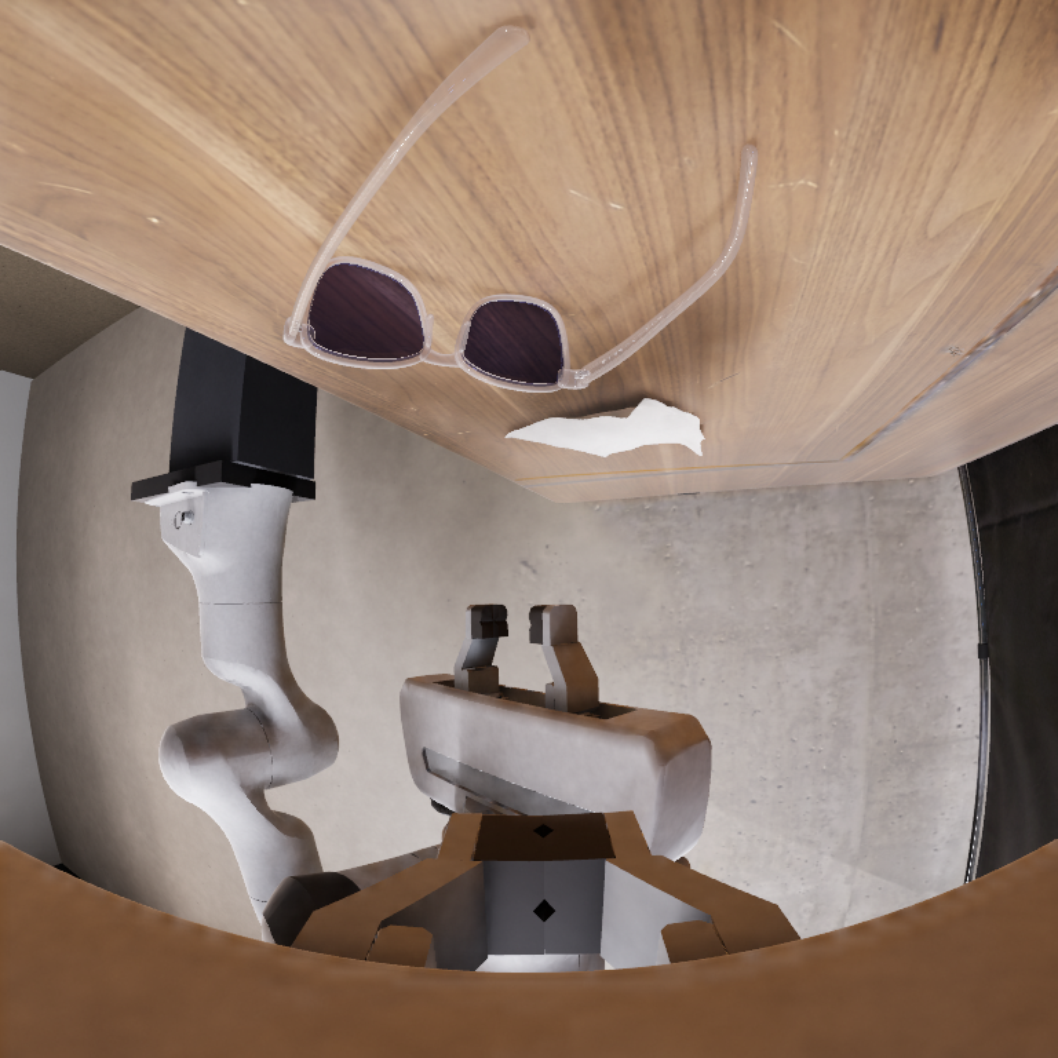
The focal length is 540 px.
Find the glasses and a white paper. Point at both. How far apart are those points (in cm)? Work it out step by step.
Glasses: pixel (375, 307), depth ≈ 21.5 cm
White paper: pixel (650, 422), depth ≈ 48.5 cm
Offset in the image plane ≈ 17.8 cm
Depth offset = 48.5 − 21.5 = 27.0 cm
Straight-line distance = √(offset in the image plane² + depth offset²) = √(17.8² + 27.0²) = 32.3 cm
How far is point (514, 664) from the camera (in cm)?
103.1
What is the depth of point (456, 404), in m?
0.416
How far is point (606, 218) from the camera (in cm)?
18.8
